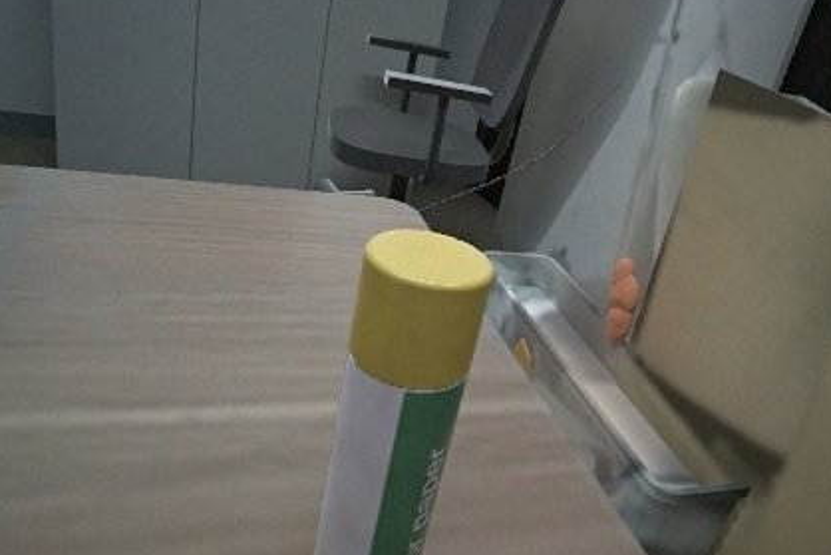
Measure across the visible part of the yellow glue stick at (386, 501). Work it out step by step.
True size ≈ 2.6 cm
Endpoints: (324, 491), (433, 510)
Size in pixels = √((433 − 324)² + (510 − 491)²) = 111 px
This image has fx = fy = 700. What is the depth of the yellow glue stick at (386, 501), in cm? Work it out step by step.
Depth = focal length × true size / size in pixels = 700 × 2.6 / 111 = 16.4 cm
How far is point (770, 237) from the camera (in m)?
1.052
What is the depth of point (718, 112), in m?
1.164
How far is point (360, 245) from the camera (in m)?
0.382
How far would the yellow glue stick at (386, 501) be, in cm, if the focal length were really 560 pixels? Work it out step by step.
Depth = focal length × true size / size in pixels = 560 × 2.6 / 111 = 13.1 cm
